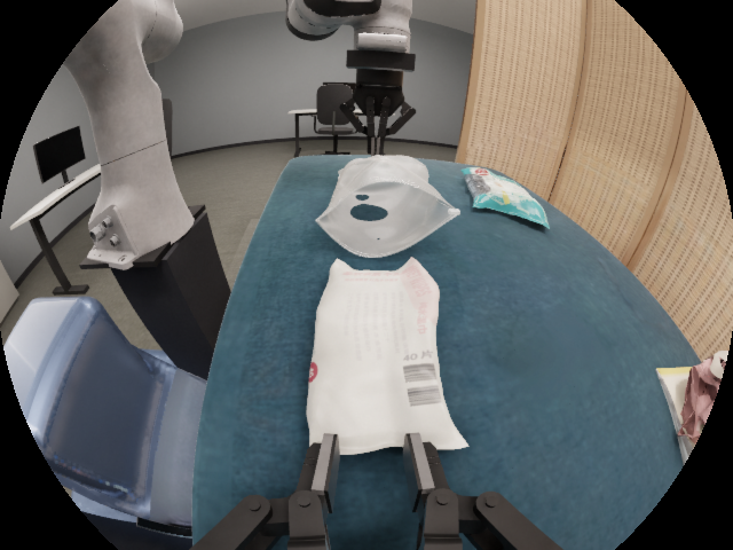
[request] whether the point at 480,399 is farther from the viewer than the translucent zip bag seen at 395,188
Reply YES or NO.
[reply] NO.
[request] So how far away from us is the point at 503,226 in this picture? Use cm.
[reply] 39.0
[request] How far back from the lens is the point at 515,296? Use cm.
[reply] 25.1
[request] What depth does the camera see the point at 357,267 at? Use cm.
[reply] 27.2
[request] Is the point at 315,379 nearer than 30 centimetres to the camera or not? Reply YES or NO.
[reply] YES.
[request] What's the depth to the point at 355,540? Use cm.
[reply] 8.5
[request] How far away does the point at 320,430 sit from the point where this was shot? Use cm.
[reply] 12.7
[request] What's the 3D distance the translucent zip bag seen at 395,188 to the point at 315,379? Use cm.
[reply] 37.7
